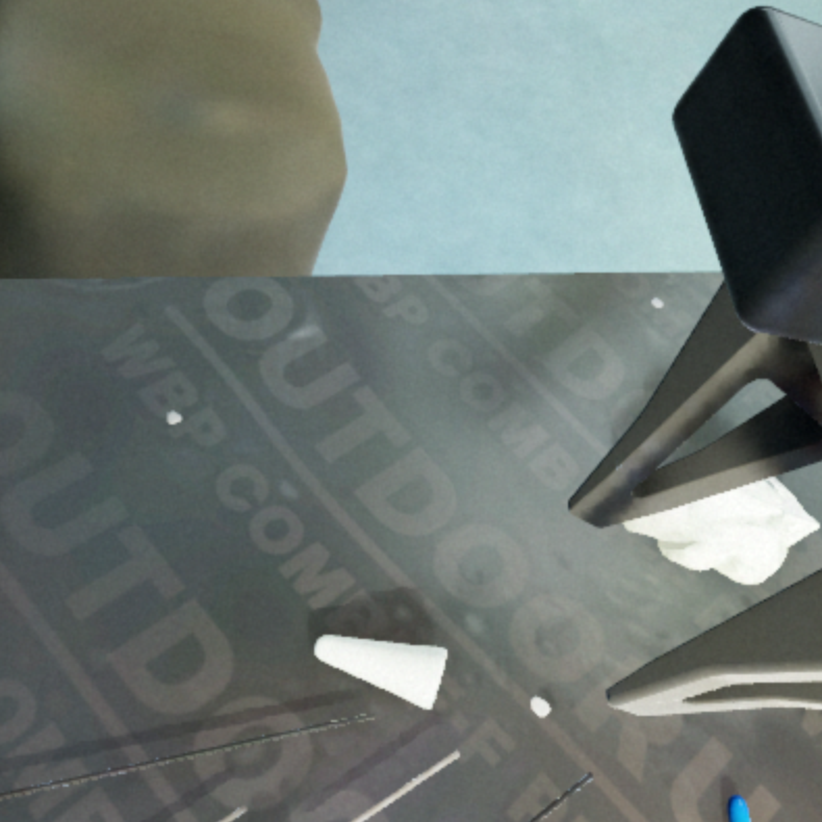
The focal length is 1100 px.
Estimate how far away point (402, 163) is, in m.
1.62
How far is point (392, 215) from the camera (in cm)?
154.9
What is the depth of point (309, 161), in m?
0.84
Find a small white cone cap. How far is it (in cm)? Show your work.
Pixel: (386, 671)
Opposite edges: (318, 639), (441, 680)
Span in the image = √((441 − 318)² + (680 − 639)²) = 130 px
True span ≈ 3.4 cm
Distance from the camera = focal length × true span ÷ span in the image = 1100 × 3.4 ÷ 130 = 28.8 cm
